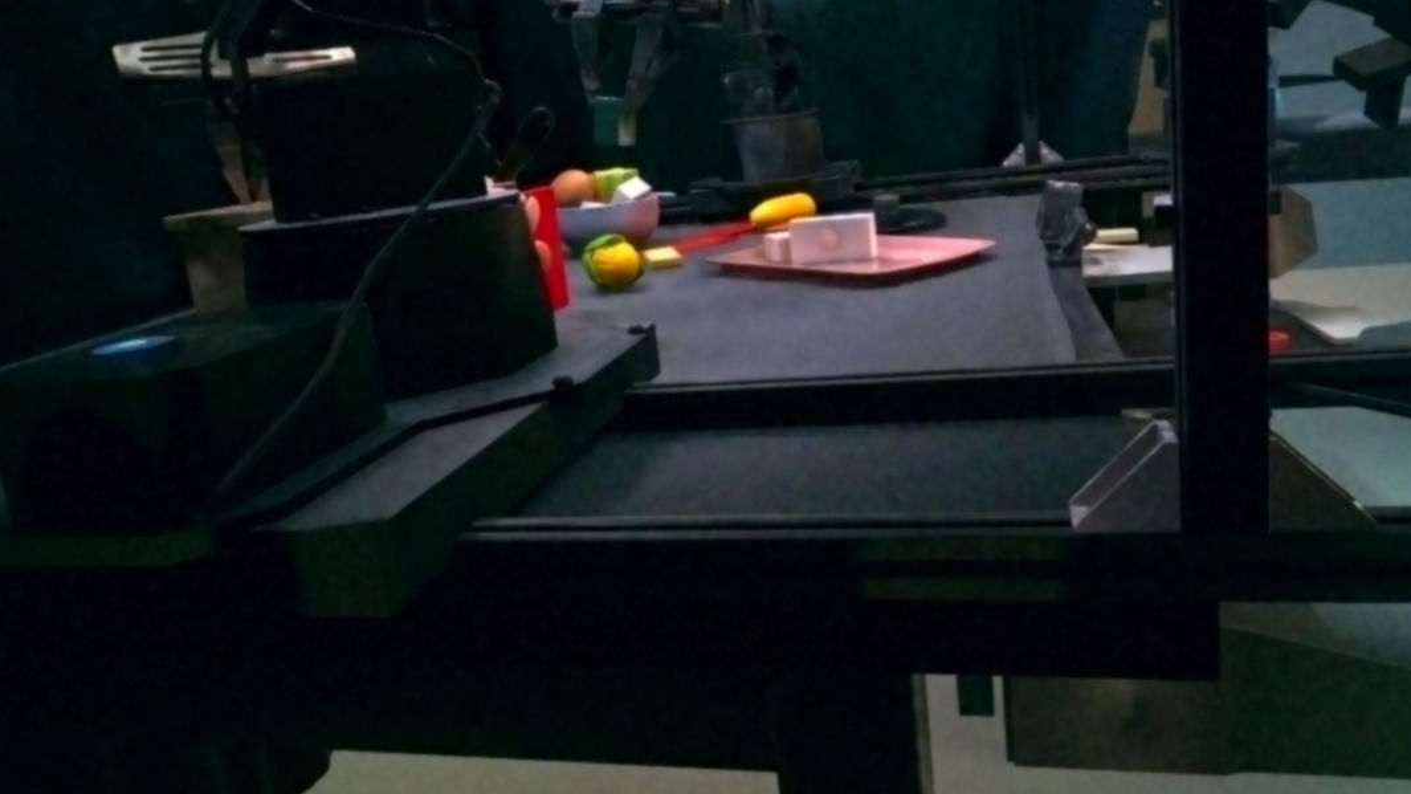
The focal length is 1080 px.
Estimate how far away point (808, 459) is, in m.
0.45
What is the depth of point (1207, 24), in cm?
26.3
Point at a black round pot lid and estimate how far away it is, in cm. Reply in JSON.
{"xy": [889, 218], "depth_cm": 107.1}
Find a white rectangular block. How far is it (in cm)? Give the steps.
Pixel: (852, 240)
Opposite edges: (789, 241), (875, 235)
Apparent size = √((875 − 789)² + (241 − 235)²) = 86 px
Real size ≈ 7.3 cm
Depth = focal length × real size / apparent size = 1080 × 7.3 / 86 = 91.7 cm
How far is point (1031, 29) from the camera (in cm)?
137.9
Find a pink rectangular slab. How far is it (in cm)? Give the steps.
Pixel: (893, 249)
Opposite edges: (733, 271), (987, 248)
Apparent size = √((987 − 733)² + (271 − 248)²) = 255 px
Real size ≈ 21.2 cm
Depth = focal length × real size / apparent size = 1080 × 21.2 / 255 = 89.8 cm
